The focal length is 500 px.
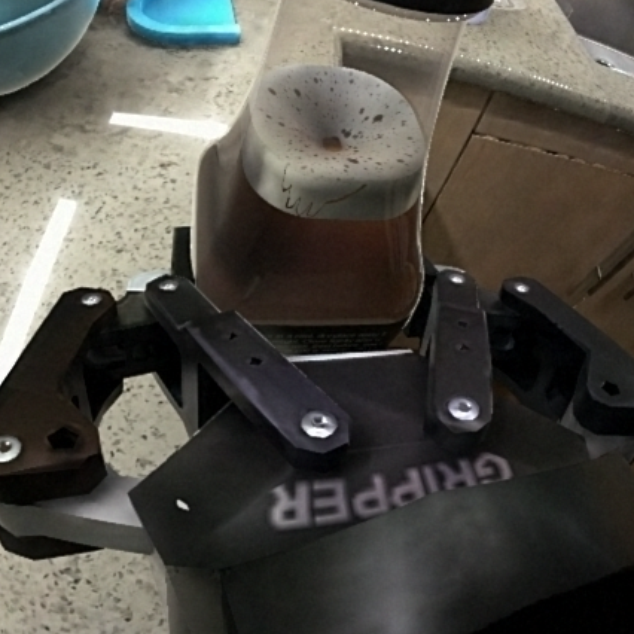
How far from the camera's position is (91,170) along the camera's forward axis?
0.996 ft

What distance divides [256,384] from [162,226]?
9.40 inches

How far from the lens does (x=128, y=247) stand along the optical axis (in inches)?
11.22

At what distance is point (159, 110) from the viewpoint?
0.338 m

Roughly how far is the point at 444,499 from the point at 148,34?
443 mm

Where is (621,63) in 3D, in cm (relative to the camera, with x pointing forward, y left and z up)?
(85.3, -68.7, 49.1)

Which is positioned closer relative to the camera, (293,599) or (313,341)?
(293,599)

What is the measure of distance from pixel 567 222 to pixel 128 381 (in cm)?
68.8

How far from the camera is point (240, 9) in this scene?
0.417 m

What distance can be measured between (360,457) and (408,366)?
29mm

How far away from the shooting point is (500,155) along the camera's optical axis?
0.593 meters

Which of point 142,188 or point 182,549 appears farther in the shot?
point 142,188

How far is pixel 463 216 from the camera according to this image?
0.710 m

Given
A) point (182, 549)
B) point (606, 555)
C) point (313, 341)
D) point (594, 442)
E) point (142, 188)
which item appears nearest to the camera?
point (606, 555)

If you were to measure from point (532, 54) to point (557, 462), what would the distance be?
54.7cm

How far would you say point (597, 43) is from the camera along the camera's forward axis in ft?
2.839

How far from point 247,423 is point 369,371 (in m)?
0.028

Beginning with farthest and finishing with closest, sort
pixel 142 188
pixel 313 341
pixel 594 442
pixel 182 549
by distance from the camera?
1. pixel 142 188
2. pixel 313 341
3. pixel 594 442
4. pixel 182 549

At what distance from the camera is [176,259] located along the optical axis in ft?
0.435

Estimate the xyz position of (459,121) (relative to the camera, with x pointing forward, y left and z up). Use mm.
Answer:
(549, -176, 222)

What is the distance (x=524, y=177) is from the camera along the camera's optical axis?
2.056 ft

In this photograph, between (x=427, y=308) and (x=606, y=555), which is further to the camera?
(x=427, y=308)

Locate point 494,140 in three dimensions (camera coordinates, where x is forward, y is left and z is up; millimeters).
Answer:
(571, -228, 206)
